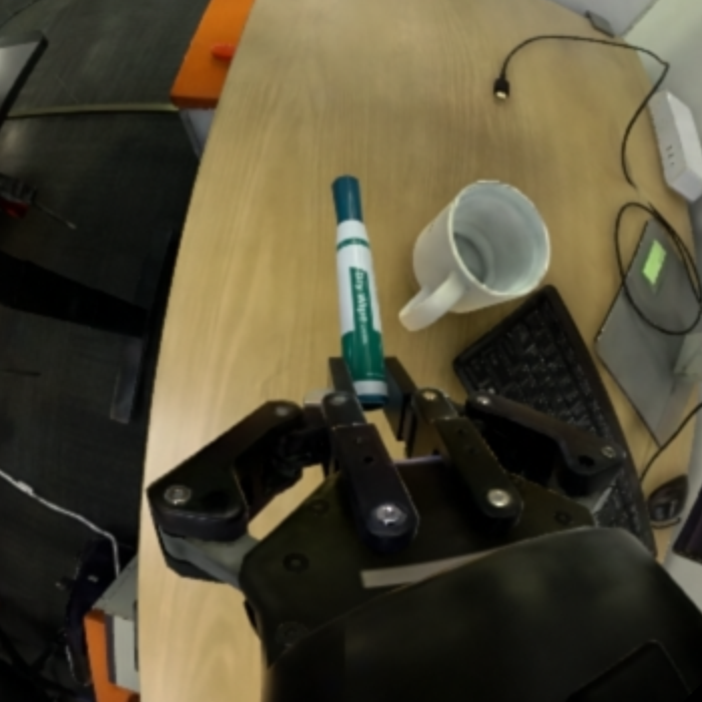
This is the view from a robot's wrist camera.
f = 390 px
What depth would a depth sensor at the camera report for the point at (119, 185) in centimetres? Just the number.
102.8
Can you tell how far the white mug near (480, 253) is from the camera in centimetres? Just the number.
34.9
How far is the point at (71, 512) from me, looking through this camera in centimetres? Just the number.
96.9
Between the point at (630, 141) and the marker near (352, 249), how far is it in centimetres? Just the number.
57.6
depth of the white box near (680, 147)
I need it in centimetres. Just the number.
39.0
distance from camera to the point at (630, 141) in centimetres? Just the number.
43.3
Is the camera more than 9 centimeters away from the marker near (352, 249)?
yes
